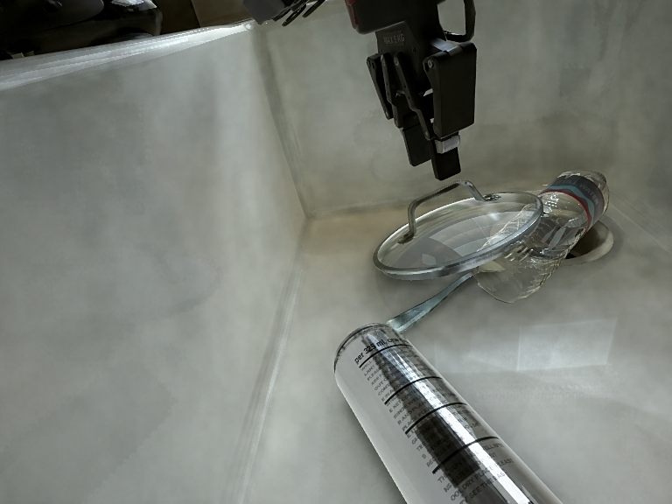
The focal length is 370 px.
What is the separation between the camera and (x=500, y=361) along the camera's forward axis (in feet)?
0.90

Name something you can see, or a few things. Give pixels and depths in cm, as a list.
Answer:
- clear glass lid (496,219): 32.5 cm
- plastic bottle (561,234): 31.9 cm
- can (412,444): 18.0 cm
- utensil (423,310): 33.0 cm

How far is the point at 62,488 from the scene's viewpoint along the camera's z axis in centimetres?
12.8

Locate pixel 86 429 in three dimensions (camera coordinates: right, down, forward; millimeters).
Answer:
(-94, 67, 140)

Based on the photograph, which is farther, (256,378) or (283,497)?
(256,378)

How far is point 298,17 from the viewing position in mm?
402

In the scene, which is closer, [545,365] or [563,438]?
[563,438]

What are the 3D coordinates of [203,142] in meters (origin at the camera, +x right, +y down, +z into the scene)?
(-0.094, -0.078, 0.265)

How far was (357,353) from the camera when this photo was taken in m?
0.23

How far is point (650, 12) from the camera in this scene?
1.103 feet

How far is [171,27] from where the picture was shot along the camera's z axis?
1.538ft

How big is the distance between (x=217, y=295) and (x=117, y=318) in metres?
0.09

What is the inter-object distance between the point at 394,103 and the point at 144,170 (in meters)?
0.21

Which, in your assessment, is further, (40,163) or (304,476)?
(304,476)

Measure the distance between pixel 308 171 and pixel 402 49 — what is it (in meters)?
0.24

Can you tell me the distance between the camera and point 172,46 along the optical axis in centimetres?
24.3

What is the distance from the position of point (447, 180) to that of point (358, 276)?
0.640 feet

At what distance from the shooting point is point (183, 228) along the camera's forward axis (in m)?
0.23
